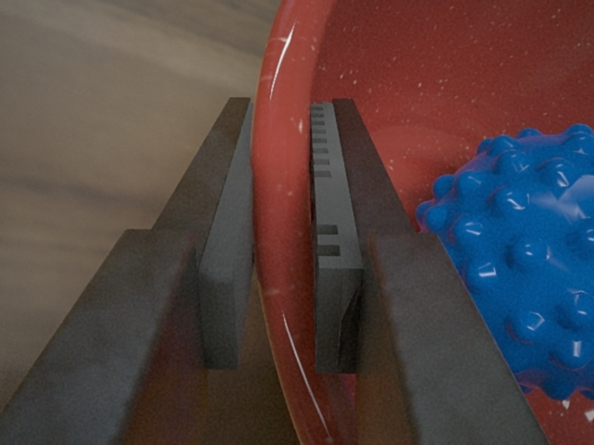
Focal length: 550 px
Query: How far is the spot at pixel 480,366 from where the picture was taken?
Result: Around 0.031 m.
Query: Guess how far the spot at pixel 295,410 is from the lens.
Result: 0.061 m, roughly.
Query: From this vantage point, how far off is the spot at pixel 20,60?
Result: The spot at pixel 20,60 sits about 0.118 m away.
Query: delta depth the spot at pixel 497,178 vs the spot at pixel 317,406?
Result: About 0.051 m further away.
